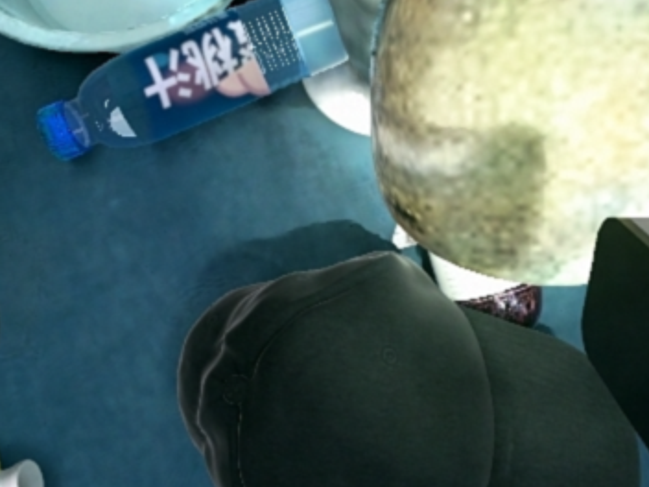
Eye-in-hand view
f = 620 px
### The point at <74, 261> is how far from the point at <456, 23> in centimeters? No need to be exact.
approximately 41 cm

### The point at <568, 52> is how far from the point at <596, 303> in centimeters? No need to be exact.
approximately 5 cm

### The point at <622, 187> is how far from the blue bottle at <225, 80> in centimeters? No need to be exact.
approximately 34 cm

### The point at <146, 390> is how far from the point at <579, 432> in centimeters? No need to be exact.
approximately 29 cm

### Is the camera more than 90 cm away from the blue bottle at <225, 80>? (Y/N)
N

